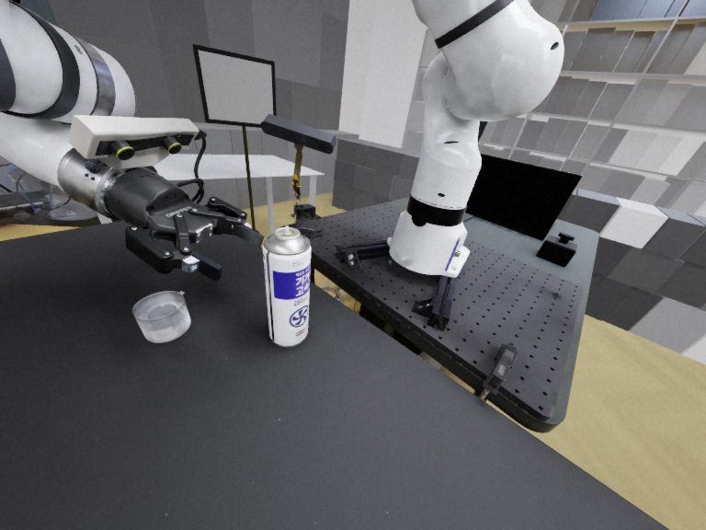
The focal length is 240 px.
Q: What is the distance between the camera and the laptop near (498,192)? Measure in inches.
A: In this image, the depth of the laptop near (498,192) is roughly 36.0 inches.
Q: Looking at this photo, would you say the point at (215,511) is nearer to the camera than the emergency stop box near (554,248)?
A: yes
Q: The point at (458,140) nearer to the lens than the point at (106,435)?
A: no
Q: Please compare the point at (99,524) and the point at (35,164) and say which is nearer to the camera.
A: In the comparison between the point at (99,524) and the point at (35,164), the closer to the camera is the point at (99,524).
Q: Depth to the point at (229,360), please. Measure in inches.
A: The camera is separated from the point at (229,360) by 13.6 inches.
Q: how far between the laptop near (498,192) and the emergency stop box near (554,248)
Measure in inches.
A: From the laptop near (498,192) to the emergency stop box near (554,248) it is 11.7 inches.
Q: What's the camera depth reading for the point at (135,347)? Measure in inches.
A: Along the camera's viewing axis, the point at (135,347) is 13.5 inches out.
